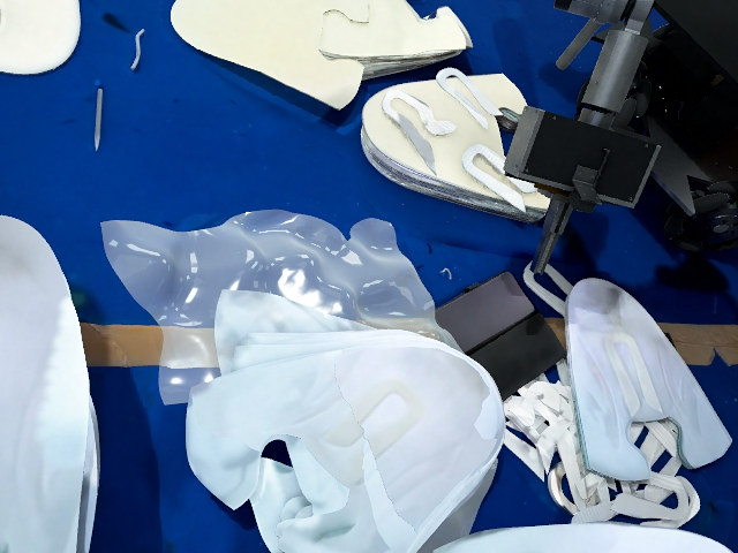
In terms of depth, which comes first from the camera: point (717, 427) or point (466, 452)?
point (466, 452)
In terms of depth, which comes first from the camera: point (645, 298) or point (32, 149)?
point (32, 149)
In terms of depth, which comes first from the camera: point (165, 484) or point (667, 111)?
point (165, 484)
